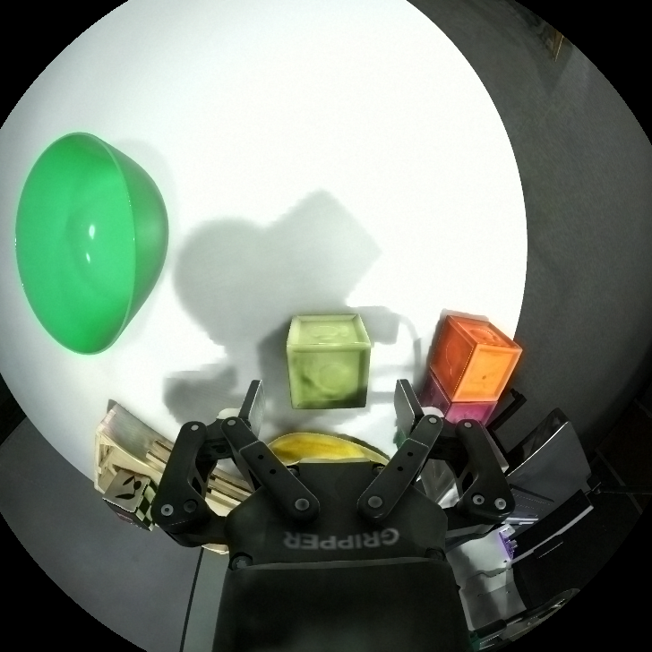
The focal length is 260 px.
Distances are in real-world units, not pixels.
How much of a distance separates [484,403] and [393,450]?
14.0 cm

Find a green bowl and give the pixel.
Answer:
(71, 218)

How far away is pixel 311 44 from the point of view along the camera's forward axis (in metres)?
0.11

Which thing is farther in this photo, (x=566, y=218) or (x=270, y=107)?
(x=566, y=218)

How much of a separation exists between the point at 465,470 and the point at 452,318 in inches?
5.39

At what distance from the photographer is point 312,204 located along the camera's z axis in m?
0.17

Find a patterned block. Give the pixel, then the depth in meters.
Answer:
(128, 488), 0.275 meters

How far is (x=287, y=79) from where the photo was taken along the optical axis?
0.13 meters

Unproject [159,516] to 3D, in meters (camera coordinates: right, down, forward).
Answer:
(-0.060, 0.070, 0.061)

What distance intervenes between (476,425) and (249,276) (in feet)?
0.60

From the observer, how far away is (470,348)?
174 mm

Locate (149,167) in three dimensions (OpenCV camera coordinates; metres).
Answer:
(-0.147, -0.131, 0.150)

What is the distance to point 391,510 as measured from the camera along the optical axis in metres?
0.07

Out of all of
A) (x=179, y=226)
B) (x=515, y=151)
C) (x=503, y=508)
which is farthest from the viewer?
(x=515, y=151)

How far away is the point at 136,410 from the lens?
25.4 centimetres

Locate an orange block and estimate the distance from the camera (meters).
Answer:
(467,352), 0.177 meters

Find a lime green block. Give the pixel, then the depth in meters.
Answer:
[330, 357], 0.166 meters

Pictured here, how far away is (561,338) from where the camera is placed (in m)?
1.12

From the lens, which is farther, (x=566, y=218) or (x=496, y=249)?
(x=566, y=218)

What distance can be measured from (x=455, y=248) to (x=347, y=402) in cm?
15.0

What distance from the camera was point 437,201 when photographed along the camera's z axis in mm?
173
